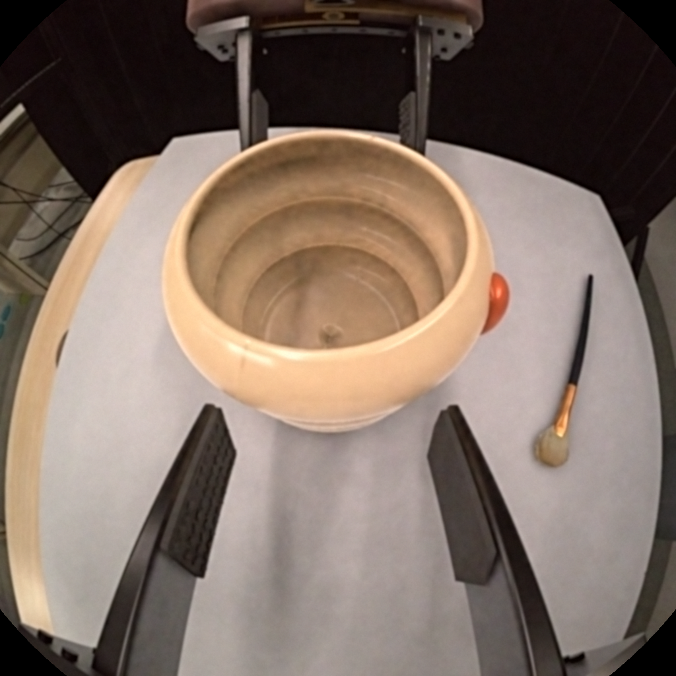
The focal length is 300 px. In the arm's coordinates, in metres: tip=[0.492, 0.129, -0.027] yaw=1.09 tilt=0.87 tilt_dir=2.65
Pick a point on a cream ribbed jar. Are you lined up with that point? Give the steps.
Cream ribbed jar: at (290, 272)
Spot straight below the gripper: (332, 438)
Error right in the picture ~ -0.025 m
Error up in the picture ~ 0.094 m
Picture right, in the arm's axes = (cos(yaw), sin(yaw)) = (cos(1.09), sin(1.09)) = (0.462, 0.887)
Picture up, in the arm's axes = (-sin(yaw), cos(yaw)) = (-0.887, 0.462)
Move = error right * picture right + error up * picture up = -0.025 * (0.462, 0.887) + 0.094 * (-0.887, 0.462) = (-0.095, 0.021) m
New position = tip + move = (0.492, 0.129) + (-0.095, 0.021) = (0.397, 0.150) m
Length of the move = sqrt((-0.095)**2 + 0.021**2) = 0.097 m
Lined up (within 0.02 m)? 0.097 >= 0.02, so no
